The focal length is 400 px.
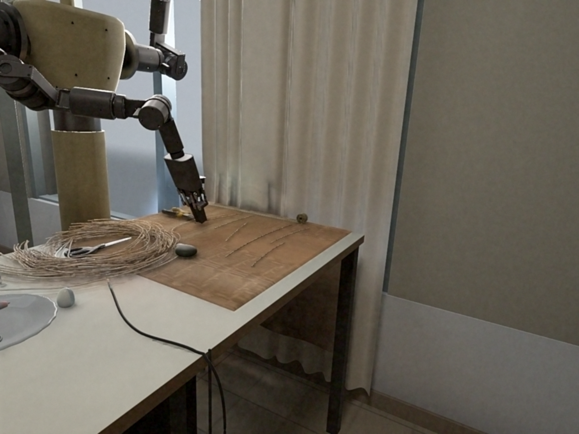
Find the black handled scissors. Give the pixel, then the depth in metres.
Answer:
(78,250), 0.937 metres

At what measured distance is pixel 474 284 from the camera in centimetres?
122.2

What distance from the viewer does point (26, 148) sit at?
91.39 inches

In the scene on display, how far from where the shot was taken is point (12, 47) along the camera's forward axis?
3.449 ft

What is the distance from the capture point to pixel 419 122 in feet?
3.946

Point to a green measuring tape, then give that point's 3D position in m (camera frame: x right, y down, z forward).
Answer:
(303, 218), at (0.045, 0.004, 1.240)

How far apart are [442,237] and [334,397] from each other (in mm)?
632

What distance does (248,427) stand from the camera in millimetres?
1365

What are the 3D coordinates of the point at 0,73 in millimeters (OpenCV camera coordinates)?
(-590, -293, 807)

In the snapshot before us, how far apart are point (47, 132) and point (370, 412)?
2.370 meters

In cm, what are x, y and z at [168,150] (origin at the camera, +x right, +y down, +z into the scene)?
(-31.7, -17.6, 104.2)

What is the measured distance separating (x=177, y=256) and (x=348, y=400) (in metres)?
0.972

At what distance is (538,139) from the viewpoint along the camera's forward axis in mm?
1062

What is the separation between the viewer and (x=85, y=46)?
3.857 feet

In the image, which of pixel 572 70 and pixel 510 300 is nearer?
pixel 572 70

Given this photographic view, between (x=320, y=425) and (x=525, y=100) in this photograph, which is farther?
(x=320, y=425)

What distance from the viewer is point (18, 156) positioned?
4.842 ft

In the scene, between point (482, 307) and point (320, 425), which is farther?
point (320, 425)

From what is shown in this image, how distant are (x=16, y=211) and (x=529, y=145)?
176.2 centimetres
